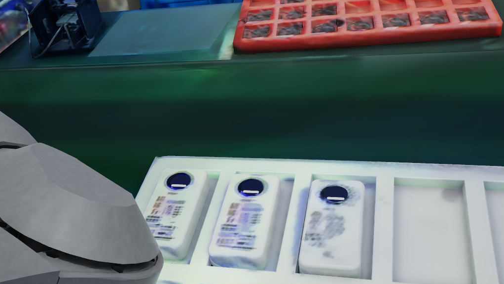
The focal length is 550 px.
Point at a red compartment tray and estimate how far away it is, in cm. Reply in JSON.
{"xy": [363, 5], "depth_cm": 115.5}
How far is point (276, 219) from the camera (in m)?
0.741
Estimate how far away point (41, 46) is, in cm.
128.2
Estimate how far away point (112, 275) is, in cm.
30.5
